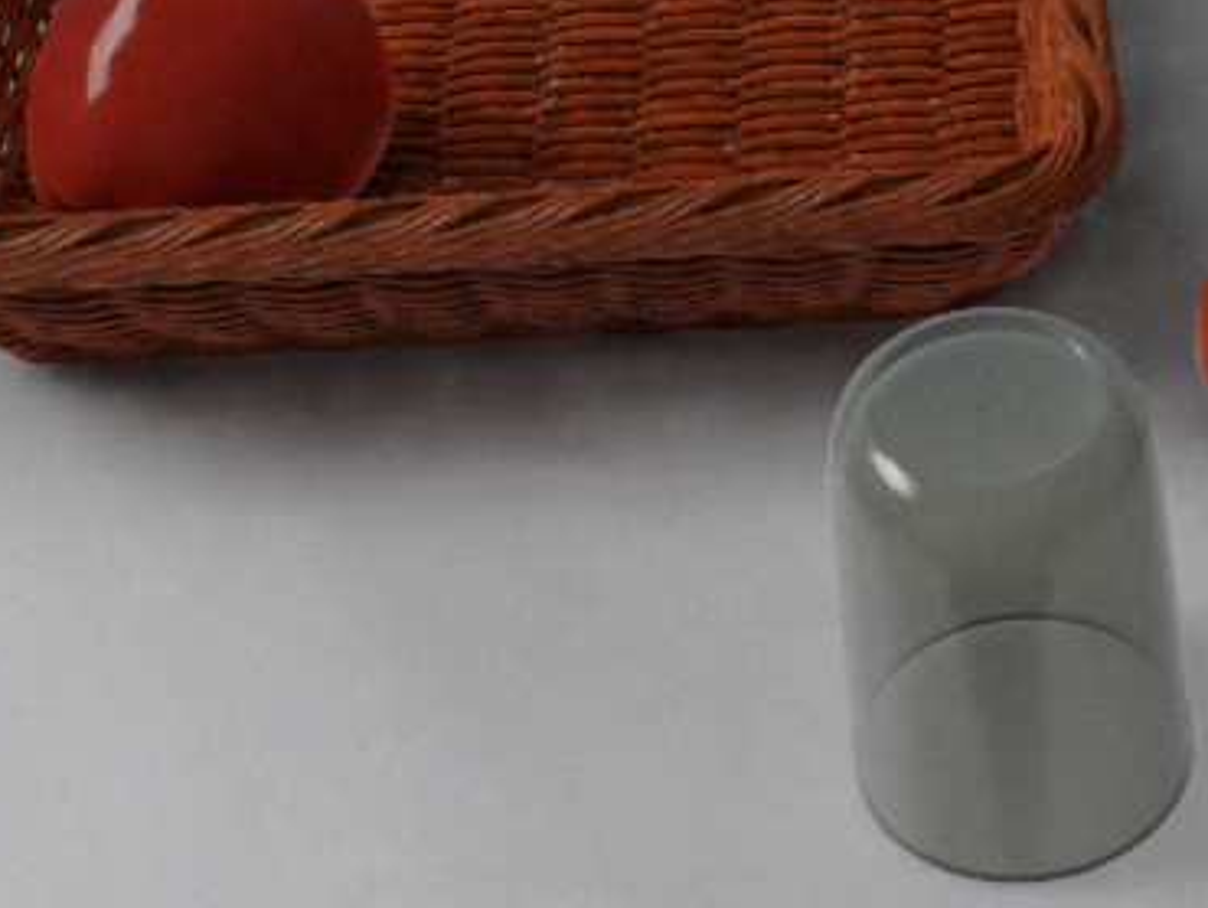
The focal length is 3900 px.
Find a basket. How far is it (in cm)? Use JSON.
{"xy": [667, 275], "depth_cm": 83.0}
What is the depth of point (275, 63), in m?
0.848
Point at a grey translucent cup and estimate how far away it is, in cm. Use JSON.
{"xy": [1030, 517], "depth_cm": 69.2}
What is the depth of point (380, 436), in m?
0.861
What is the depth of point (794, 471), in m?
0.839
